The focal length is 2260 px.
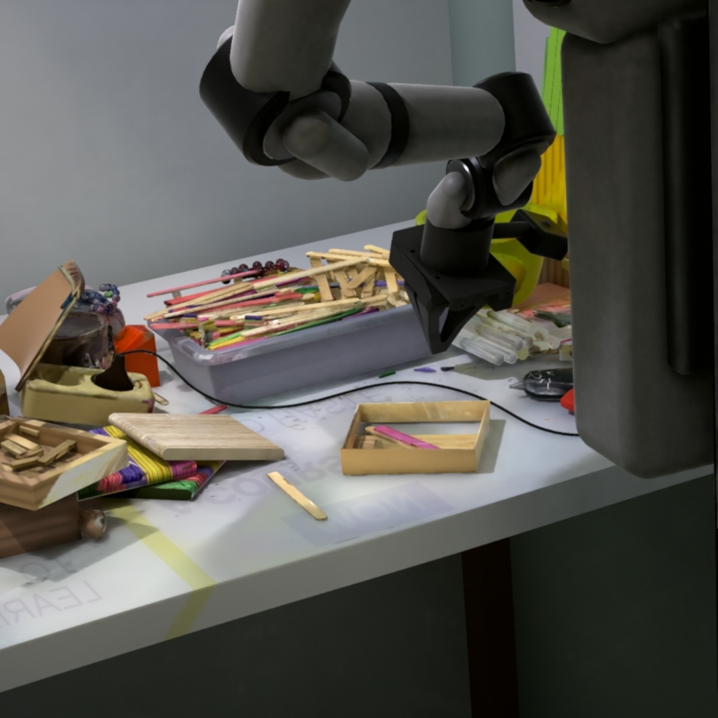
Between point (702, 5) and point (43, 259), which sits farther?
point (43, 259)

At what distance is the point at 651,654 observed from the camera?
234.0 cm

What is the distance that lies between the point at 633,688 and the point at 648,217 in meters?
1.119

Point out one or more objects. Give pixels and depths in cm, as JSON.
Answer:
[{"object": "brown box", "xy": [51, 460], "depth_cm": 167.0}, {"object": "popsicle stick", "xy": [247, 284], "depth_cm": 197.4}, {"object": "glue stick", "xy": [495, 338], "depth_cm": 197.6}]

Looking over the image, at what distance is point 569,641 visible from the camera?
2.473 meters

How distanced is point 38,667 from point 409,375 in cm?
52.6

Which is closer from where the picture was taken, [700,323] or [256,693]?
[700,323]

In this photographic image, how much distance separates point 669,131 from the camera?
133.5cm

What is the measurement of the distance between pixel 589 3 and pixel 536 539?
122.8 centimetres

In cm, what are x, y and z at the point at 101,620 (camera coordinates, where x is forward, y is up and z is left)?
(155.6, -18.1, 17.8)

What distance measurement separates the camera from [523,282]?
202.8 centimetres

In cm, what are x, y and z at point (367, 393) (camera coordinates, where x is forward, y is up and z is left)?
(192.0, -2.9, -0.7)

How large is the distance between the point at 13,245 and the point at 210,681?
552 mm

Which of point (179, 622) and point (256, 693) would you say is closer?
point (179, 622)

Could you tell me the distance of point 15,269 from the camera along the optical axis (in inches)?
85.99

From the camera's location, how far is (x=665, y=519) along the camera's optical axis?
225.8cm

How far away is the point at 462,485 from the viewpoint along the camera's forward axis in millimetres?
1722

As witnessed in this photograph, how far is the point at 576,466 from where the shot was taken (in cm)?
173.9
